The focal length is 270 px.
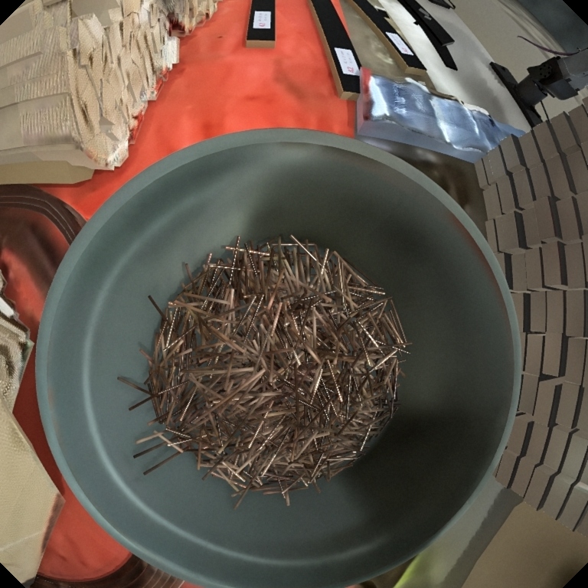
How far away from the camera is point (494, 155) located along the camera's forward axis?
0.25 m

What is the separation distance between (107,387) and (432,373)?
0.25 metres

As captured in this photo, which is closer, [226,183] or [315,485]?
[226,183]

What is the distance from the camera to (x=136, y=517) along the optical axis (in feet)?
0.38

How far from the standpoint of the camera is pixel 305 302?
8.17 inches

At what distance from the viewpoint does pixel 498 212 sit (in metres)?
0.26

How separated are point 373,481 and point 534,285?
0.25m

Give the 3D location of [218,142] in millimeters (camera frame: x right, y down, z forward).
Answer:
(-40, -81, 128)

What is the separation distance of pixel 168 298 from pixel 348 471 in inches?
8.71

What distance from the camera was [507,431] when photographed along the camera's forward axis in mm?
140

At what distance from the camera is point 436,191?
0.477 feet

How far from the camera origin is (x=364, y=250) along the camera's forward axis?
212 millimetres

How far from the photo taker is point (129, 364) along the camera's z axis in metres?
0.18

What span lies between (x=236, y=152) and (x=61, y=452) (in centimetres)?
19.9

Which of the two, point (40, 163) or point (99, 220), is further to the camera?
point (40, 163)

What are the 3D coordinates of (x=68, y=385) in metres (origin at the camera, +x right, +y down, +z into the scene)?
(-0.132, 0.054, 0.117)

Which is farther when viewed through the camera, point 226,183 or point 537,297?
point 537,297
